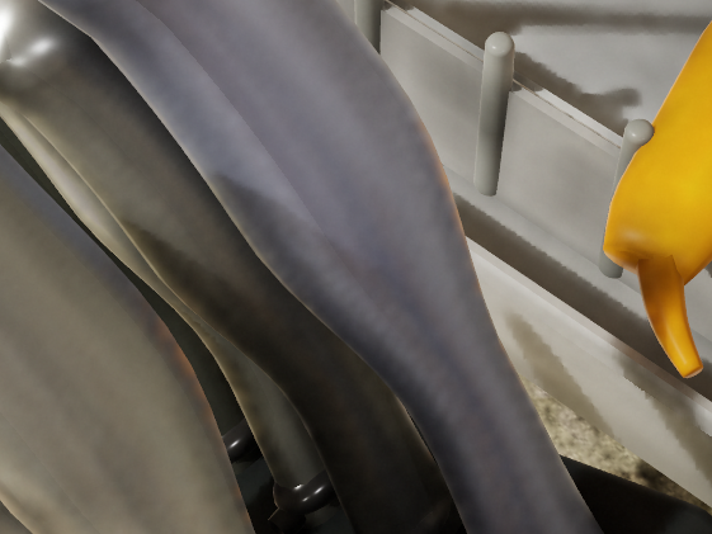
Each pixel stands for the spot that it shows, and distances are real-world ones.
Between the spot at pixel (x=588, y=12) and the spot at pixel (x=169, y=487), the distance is 0.37 meters.
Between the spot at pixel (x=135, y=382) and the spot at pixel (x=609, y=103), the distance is 0.35 meters.
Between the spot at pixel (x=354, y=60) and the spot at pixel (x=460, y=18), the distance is 0.34 meters.
